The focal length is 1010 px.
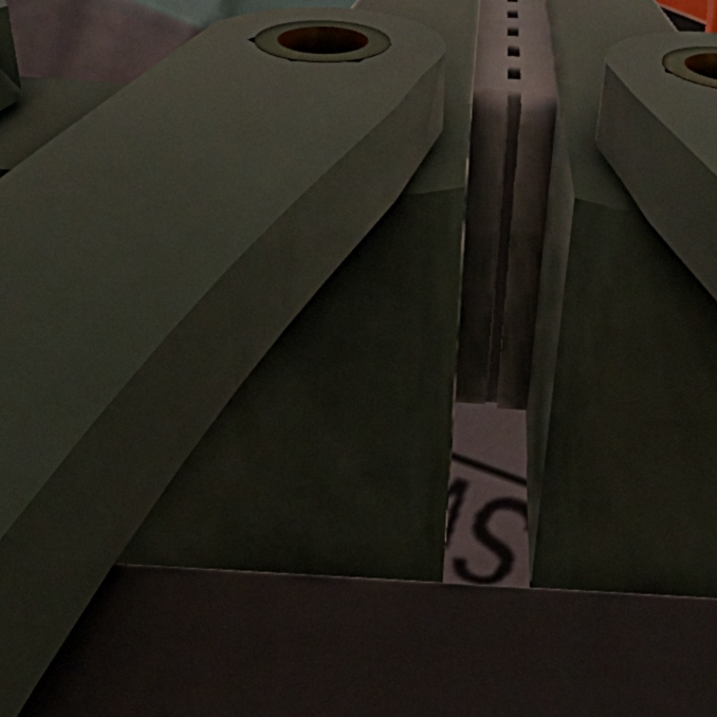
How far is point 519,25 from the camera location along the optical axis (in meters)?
0.065

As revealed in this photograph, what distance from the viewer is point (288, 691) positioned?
2.3 centimetres

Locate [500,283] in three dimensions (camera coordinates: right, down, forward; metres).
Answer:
(0.009, -0.005, 0.061)

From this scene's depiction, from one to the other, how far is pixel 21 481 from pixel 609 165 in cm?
3.1

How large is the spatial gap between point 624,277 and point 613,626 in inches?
0.85

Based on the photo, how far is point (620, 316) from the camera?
4.3 cm

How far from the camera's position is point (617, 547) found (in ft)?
0.167

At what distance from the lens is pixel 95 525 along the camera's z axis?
0.023 m

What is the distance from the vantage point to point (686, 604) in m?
0.024

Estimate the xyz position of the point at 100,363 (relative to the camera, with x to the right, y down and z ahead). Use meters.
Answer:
(-0.006, 0.000, 0.024)

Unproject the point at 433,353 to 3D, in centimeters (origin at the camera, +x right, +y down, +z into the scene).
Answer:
(0.3, 0.0, 4.7)

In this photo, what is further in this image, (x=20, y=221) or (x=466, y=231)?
(x=466, y=231)

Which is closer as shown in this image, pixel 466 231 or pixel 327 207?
pixel 327 207

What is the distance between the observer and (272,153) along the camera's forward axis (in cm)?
3.4

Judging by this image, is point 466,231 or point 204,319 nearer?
point 204,319

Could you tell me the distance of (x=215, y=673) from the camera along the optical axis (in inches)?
0.92

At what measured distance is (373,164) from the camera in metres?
0.036

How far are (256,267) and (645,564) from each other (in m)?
0.031
